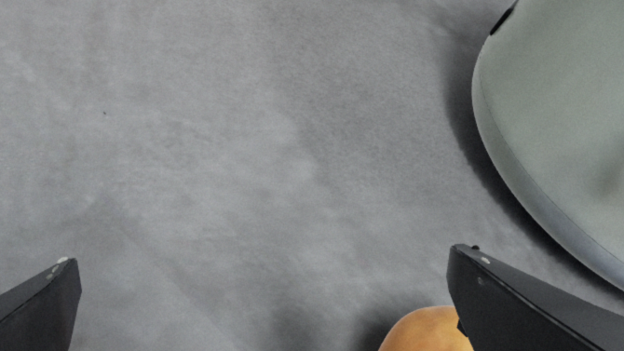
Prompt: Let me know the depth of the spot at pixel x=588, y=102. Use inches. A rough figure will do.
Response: 12 inches

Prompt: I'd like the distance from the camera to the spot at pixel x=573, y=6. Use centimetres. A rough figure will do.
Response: 31 centimetres

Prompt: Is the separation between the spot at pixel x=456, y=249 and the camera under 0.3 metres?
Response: yes

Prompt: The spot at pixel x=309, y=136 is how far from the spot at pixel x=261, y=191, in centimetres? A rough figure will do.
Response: 6 centimetres

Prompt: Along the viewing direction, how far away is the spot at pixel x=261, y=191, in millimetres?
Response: 298 millimetres

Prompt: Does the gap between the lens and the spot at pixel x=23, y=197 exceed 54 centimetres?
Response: no

